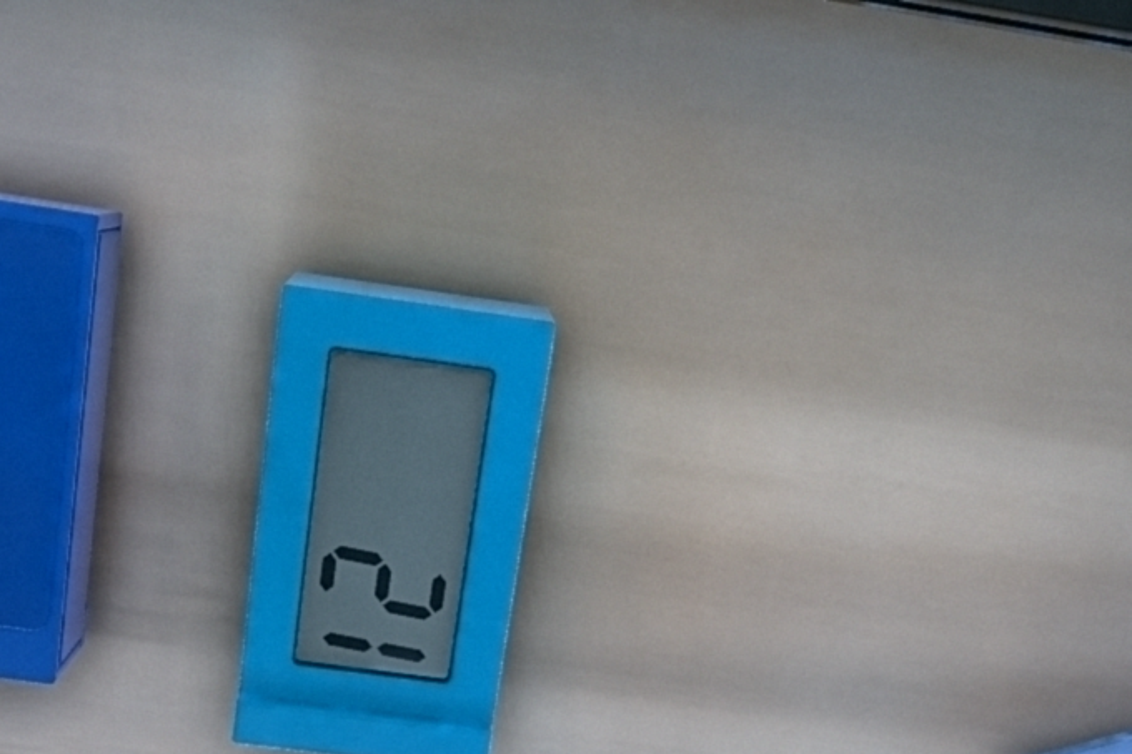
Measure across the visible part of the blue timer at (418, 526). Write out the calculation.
Physical span ≈ 3.4 cm
Opposite edges: (258, 506), (522, 539)
Apparent span = √((522 − 258)² + (539 − 506)²) = 266 px
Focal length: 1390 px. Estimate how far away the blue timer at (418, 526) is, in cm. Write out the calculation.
Distance = focal length × physical span / apparent span = 1390 × 3.4 / 266 = 17.8 cm
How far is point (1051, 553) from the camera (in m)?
0.20
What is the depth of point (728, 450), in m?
0.19
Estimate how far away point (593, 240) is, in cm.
18.2
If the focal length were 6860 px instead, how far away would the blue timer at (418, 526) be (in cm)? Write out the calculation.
Distance = focal length × physical span / apparent span = 6860 × 3.4 / 266 = 87.7 cm
